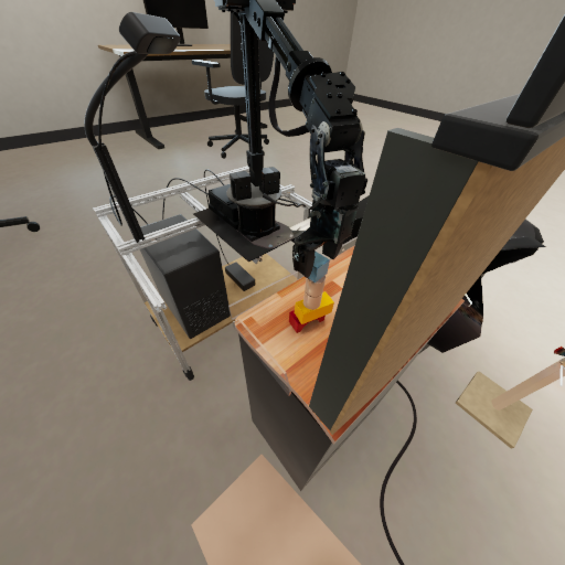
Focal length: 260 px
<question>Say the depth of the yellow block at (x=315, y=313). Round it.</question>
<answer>~0.43 m.</answer>
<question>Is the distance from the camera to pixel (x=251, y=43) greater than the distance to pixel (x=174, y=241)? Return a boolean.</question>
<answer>False</answer>
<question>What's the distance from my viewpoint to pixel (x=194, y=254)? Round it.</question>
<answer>~0.70 m.</answer>
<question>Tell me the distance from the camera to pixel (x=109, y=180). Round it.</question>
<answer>~0.50 m.</answer>
